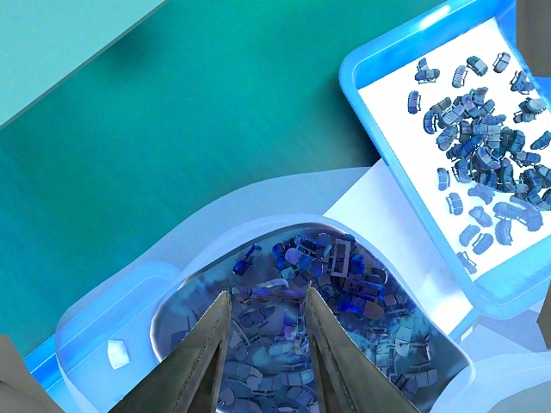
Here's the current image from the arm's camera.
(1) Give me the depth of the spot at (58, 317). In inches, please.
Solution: 9.2 inches
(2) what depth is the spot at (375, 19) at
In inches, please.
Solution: 10.2 inches
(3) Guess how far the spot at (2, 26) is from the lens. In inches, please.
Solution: 9.7 inches
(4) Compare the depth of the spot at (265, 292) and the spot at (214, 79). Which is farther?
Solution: the spot at (214, 79)
